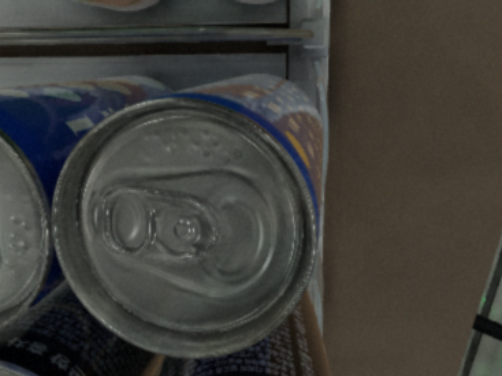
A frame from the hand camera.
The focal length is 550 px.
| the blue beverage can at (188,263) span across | 2.1 inches |
